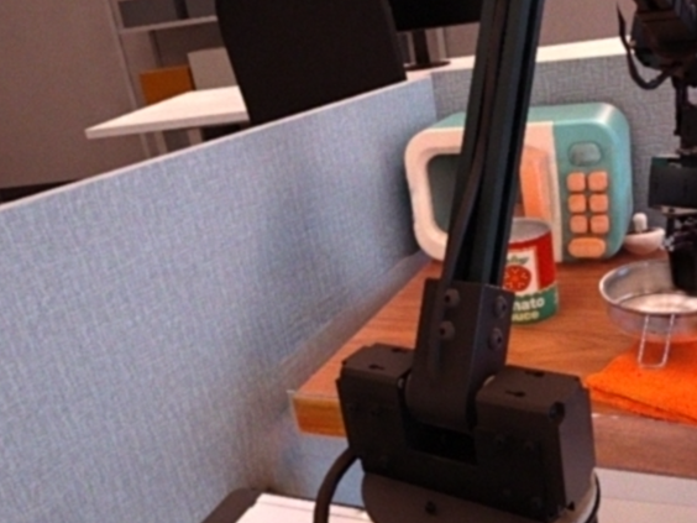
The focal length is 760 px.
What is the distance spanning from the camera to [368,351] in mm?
336

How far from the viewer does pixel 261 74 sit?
183.0 centimetres

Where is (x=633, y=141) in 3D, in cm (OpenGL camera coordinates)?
(31.5, 13.3, -80.7)

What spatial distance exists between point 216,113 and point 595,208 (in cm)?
180.0

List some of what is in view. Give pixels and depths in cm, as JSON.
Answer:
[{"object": "silver metal pan", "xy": [667, 317], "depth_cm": 51.1}]

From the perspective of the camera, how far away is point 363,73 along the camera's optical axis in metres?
1.68

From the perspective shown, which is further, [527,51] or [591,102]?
[591,102]

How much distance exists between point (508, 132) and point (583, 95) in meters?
0.56

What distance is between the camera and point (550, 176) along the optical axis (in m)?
0.75

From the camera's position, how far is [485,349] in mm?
295

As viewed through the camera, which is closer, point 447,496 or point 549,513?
point 549,513

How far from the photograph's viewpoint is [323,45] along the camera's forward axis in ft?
5.55

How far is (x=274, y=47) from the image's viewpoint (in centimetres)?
176.6

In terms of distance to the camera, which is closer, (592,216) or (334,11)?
(592,216)

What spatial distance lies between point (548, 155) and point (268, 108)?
4.004 ft

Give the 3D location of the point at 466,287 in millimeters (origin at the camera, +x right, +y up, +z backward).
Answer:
(47, -10, -295)

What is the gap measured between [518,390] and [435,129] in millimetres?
559

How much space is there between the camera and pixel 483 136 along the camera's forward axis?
0.31 metres
